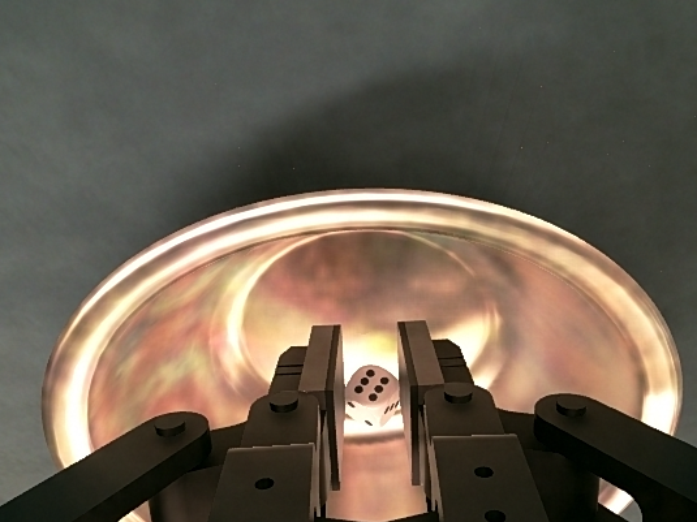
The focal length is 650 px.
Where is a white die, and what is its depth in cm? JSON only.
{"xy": [371, 405], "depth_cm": 15.5}
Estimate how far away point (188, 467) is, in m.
0.103
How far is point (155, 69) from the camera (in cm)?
13.3
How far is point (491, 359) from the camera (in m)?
0.186
